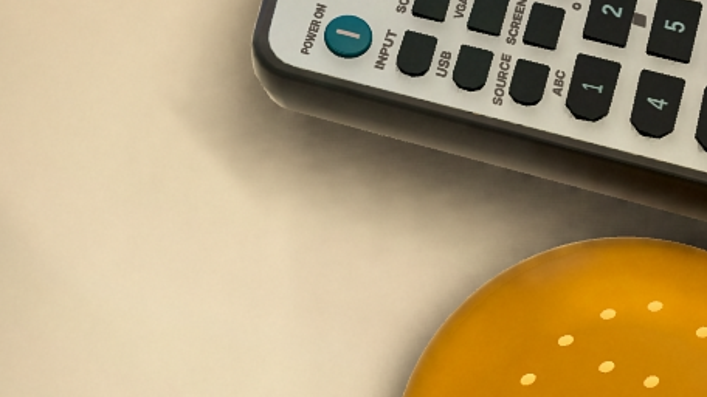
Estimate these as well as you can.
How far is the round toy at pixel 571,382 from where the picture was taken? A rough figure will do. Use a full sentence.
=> From the lens, the round toy at pixel 571,382 is about 25cm away.
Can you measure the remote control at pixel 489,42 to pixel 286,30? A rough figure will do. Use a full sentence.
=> distance from the remote control at pixel 489,42 to pixel 286,30 is roughly 3cm
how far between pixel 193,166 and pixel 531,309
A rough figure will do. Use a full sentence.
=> Between pixel 193,166 and pixel 531,309, the distance is 6cm.
